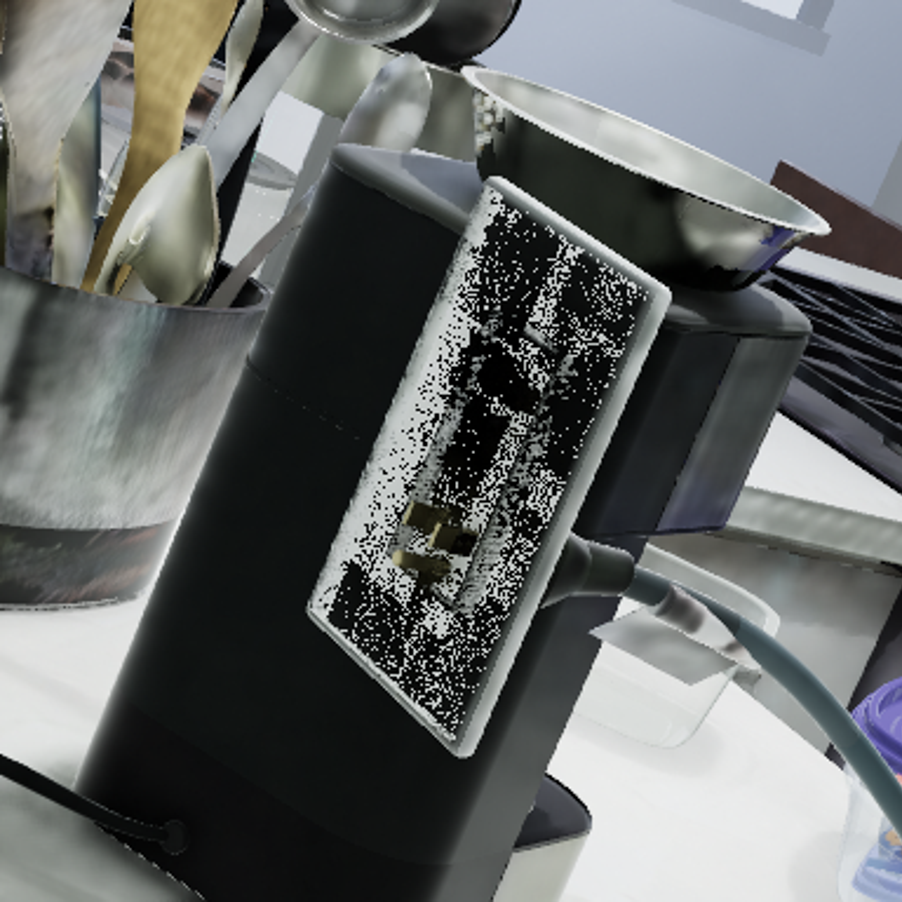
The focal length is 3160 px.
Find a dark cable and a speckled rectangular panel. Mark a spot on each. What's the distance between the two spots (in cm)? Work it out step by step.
Dark cable: pixel (689, 647), depth ≈ 82.1 cm
Speckled rectangular panel: pixel (482, 388), depth ≈ 74.9 cm
Gap in the image plane ≈ 8.3 cm
Depth gap = 82.1 − 74.9 = 7.2 cm
Distance = √(gap in the image plane² + depth gap²) = √(8.3² + 7.2²) = 11.0 cm
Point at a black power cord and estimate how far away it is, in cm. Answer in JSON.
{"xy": [50, 792], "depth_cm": 107.2}
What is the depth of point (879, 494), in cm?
222.7
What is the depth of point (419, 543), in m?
0.767
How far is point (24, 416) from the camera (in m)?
1.218
